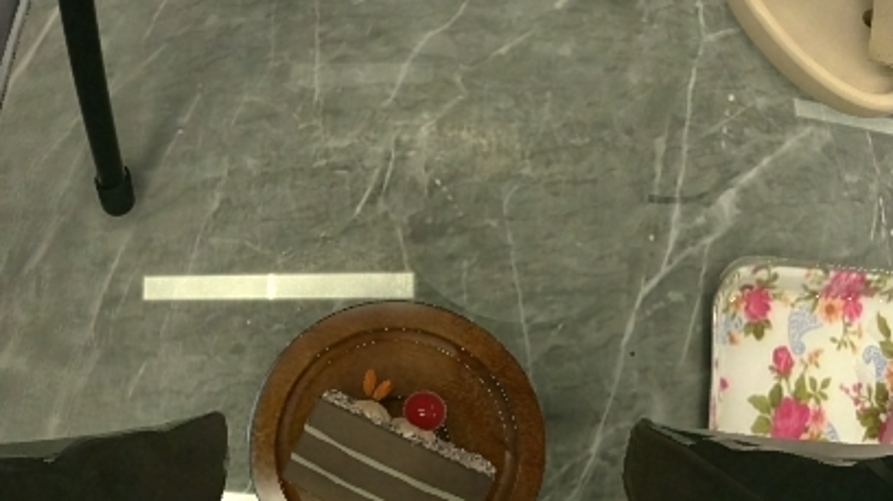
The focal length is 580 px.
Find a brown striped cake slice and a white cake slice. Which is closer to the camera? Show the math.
Brown striped cake slice: at (368, 451), depth ≈ 18.7 cm
White cake slice: at (891, 27), depth ≈ 23.5 cm
Compare the depths: 18.7 < 23.5
Closer to the camera: brown striped cake slice
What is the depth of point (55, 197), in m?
0.26
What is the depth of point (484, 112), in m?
0.26
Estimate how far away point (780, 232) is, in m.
0.25
